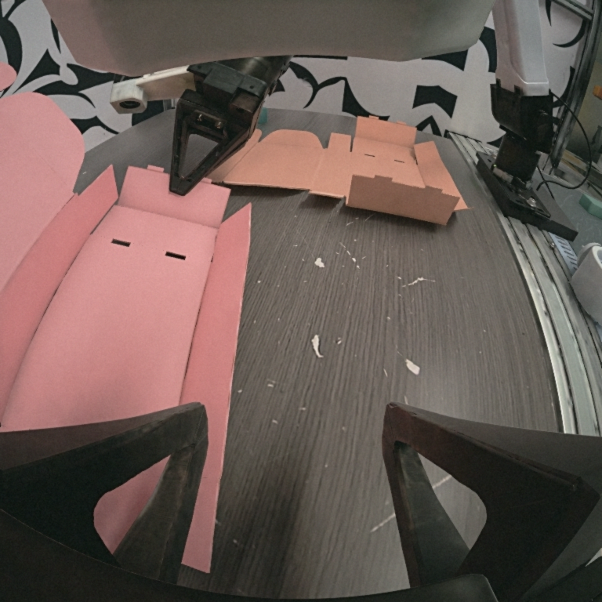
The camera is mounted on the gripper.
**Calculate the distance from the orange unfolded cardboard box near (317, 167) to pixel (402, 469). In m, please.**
0.351 m.

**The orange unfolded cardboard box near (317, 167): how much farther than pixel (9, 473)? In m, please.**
0.331 m.

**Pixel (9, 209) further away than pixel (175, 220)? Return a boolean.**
False

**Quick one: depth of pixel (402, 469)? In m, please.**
0.073 m.

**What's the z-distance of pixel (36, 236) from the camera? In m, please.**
0.124 m.

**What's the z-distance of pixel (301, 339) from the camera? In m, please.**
0.183 m.

